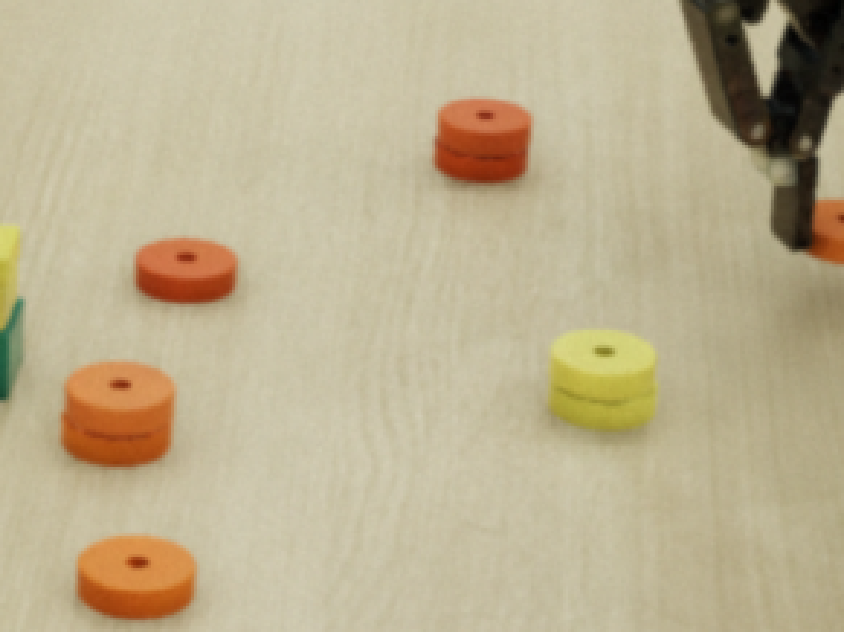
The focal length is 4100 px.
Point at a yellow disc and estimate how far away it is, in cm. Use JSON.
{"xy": [610, 352], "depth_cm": 136.7}
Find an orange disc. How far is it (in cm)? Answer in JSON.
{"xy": [839, 242], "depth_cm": 144.1}
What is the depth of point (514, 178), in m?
1.55
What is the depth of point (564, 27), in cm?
171.3
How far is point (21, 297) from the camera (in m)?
1.44
